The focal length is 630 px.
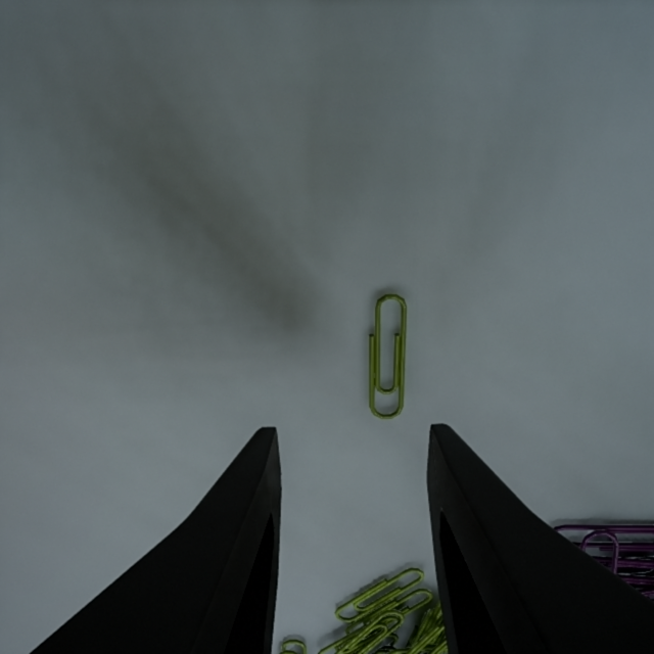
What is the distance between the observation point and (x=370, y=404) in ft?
0.46

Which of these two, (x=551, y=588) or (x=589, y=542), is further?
(x=589, y=542)

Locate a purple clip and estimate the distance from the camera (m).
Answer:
(615, 543), 0.161 m

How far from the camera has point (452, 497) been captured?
90 mm

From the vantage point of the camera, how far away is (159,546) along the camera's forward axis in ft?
0.24

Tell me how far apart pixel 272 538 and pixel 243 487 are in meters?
0.02

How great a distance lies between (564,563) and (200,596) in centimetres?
3.8

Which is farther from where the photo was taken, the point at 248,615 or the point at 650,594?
the point at 650,594

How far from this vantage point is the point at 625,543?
0.17 metres

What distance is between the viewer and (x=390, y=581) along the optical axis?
176 millimetres

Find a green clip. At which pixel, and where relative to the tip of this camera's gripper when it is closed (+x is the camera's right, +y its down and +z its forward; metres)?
(399, 380), offset (0.011, -0.011, 0.022)

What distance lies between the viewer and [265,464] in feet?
0.31

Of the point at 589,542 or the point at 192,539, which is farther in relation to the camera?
the point at 589,542

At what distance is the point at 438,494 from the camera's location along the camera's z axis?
0.333 feet

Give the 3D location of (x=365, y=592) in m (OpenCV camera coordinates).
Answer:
(0.011, 0.075, 0.179)

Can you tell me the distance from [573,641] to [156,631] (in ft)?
0.12

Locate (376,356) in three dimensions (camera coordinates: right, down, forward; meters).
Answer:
(0.010, 0.006, 0.132)

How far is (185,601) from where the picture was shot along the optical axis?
0.204ft
